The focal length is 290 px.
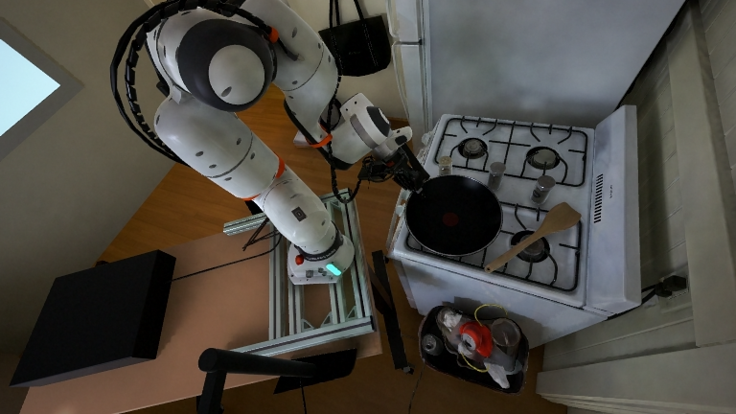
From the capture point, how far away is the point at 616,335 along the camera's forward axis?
809 mm

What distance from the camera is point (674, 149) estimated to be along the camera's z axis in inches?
28.86

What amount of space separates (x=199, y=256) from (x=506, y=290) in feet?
3.535

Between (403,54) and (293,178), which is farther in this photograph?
(403,54)

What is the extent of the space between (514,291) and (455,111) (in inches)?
30.13

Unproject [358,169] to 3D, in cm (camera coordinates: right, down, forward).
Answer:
(-7.3, -30.2, 233.2)

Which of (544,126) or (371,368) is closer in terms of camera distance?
(544,126)

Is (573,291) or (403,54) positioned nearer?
(573,291)

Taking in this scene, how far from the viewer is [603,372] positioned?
2.611 ft

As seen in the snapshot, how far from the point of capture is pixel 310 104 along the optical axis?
533 mm

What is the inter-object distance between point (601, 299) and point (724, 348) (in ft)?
0.749

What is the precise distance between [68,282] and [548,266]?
1636 mm

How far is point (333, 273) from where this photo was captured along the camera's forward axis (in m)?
0.894

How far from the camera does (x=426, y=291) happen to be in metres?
1.162

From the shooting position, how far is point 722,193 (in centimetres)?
52.5

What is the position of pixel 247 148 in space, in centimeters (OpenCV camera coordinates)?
(-19.5, -9.6, 47.3)

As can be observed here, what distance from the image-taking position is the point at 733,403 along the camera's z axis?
41.7 centimetres
